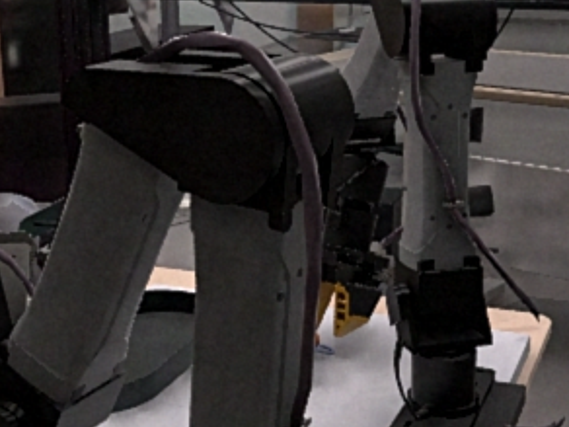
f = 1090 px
(1) More than 60 centimeters between the camera and the surface at (429, 334)? (Y/N)
Solution: Y
(2) Work out how far the surface at (186, 172) is from the camera's viewpoint. In centimetres, please. Digits only.
Solution: 53.7
(3) Taking depth into account, what's the distance between the surface at (367, 377) and the surface at (476, 213)? In centimetres, please. Digits only.
Solution: 159.8
(4) Estimate depth: the surface at (205, 414). In centimetres, please. Digits only.
Solution: 59.7
(5) Looking at this photo, is the surface at (476, 213) or the surface at (367, 377) farther from where the picture was taken?
Solution: surface at (476, 213)
(6) In the actual world, the surface at (382, 117) is how far from the surface at (186, 172)? In centimetres, please. Digits only.
Solution: 69.4
